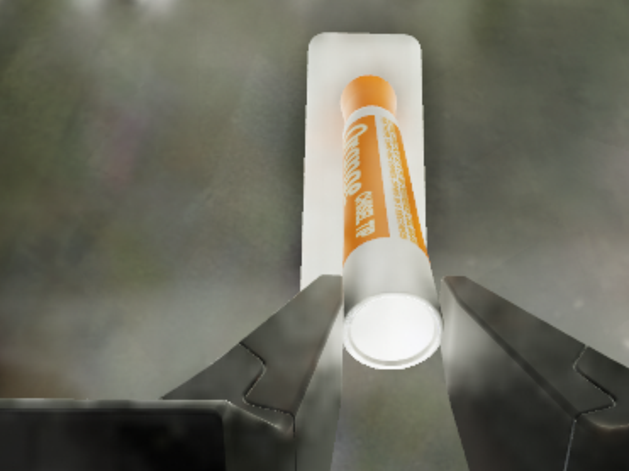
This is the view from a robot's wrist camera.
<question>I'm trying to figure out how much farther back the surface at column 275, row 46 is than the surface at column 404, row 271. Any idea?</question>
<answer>The surface at column 275, row 46 sits 132 mm further back.</answer>
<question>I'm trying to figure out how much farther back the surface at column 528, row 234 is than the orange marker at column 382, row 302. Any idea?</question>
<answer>The surface at column 528, row 234 sits 110 mm further back.</answer>
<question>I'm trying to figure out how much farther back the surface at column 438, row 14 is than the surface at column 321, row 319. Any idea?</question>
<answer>The surface at column 438, row 14 sits 155 mm further back.</answer>
